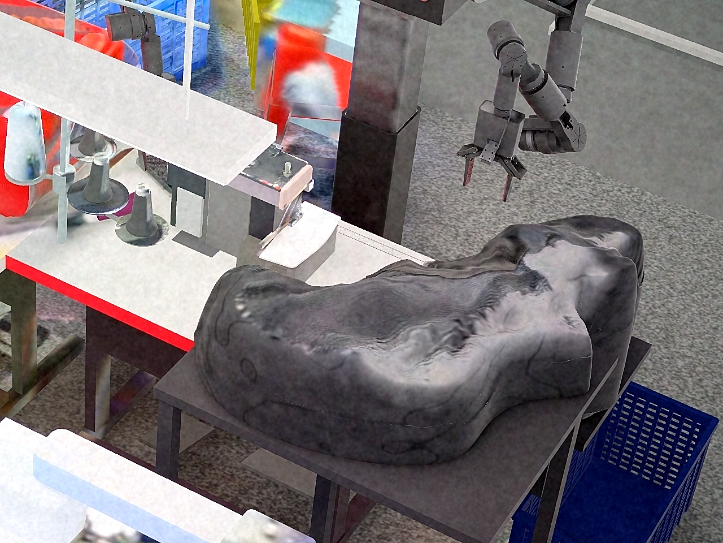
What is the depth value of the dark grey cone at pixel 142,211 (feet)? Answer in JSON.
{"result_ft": 13.1}
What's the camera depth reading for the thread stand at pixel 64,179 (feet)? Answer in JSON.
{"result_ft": 13.4}
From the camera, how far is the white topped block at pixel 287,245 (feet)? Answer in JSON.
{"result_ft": 13.6}
